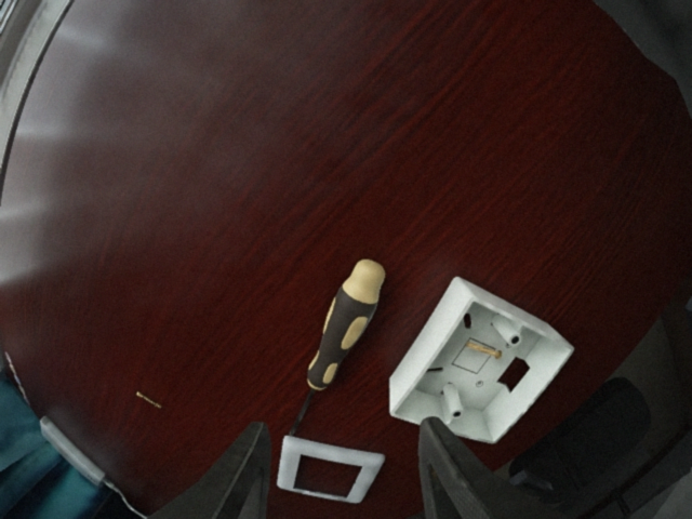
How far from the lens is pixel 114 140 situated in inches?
6.54

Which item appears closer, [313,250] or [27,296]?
[313,250]

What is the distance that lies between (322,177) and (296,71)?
0.065 meters

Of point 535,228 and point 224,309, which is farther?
point 224,309

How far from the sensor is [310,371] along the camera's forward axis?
18.7 centimetres

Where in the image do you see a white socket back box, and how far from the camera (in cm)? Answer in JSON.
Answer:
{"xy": [447, 401], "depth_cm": 18.3}

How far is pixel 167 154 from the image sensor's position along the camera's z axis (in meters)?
0.167

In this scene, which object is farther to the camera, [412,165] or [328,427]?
[328,427]

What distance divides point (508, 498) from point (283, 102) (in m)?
0.191

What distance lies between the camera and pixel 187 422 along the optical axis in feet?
0.768

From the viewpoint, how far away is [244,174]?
168mm

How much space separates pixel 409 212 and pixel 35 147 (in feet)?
1.137

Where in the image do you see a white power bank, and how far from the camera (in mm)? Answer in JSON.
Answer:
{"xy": [50, 431], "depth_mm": 282}

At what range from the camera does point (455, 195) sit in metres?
0.162

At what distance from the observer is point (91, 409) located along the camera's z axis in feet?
0.846

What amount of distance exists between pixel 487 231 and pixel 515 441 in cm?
20.0

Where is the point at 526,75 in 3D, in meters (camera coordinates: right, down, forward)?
(0.108, -0.110, 0.138)

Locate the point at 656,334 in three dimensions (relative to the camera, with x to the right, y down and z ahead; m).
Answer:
(1.571, 0.380, 0.935)

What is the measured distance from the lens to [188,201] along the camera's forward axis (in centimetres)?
17.5
